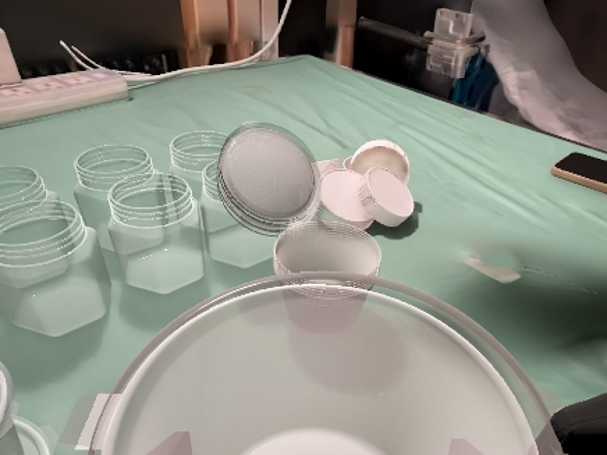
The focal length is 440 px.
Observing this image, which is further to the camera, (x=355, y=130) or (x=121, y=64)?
(x=121, y=64)

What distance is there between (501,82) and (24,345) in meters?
0.83

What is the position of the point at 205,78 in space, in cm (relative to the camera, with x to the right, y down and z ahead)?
(-15.7, -23.5, 77.3)

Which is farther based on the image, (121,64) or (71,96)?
(121,64)

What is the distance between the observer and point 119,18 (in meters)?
0.75

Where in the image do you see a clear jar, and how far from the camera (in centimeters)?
[162, 234], 29.4 centimeters

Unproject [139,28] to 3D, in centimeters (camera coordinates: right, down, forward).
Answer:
(-25.9, -31.0, 77.5)

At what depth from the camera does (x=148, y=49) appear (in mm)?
796

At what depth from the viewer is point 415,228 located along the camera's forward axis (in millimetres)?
410

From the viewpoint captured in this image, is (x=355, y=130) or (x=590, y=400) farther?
(x=355, y=130)

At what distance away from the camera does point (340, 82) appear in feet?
2.60

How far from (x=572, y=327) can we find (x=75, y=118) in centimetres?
60.0

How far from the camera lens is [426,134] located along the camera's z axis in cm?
61.2

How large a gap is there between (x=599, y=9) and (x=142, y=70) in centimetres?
151.6

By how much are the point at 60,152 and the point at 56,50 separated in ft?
0.94

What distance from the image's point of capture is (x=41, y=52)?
0.70 meters

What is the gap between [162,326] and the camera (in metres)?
0.29

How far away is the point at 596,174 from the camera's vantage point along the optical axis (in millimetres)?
503
